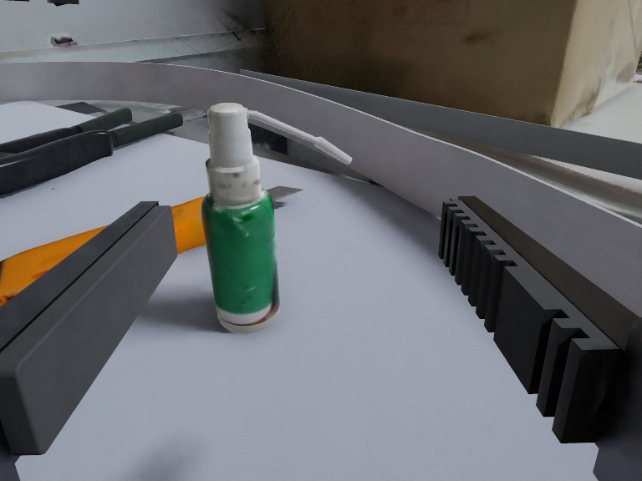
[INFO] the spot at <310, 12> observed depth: 838 mm.
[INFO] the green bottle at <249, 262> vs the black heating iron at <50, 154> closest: The green bottle.
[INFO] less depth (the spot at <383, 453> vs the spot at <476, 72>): The spot at <383, 453>.
